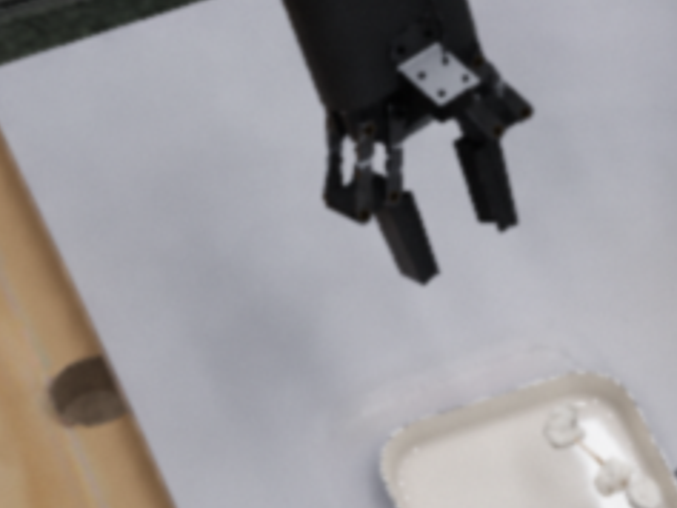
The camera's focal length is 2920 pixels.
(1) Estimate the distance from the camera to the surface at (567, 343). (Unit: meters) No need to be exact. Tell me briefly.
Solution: The camera is 1.7 metres from the surface at (567, 343).
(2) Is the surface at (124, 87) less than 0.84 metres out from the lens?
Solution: no
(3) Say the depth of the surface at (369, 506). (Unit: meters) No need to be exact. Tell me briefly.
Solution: Roughly 1.6 metres.
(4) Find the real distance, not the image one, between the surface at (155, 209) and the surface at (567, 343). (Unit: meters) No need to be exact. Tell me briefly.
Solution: ~0.3 metres
